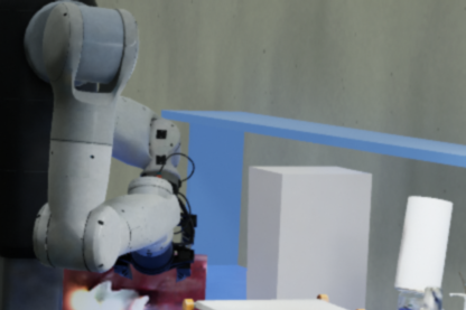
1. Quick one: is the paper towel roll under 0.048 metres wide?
no
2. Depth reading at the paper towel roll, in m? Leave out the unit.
2.65
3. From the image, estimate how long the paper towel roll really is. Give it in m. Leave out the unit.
0.15
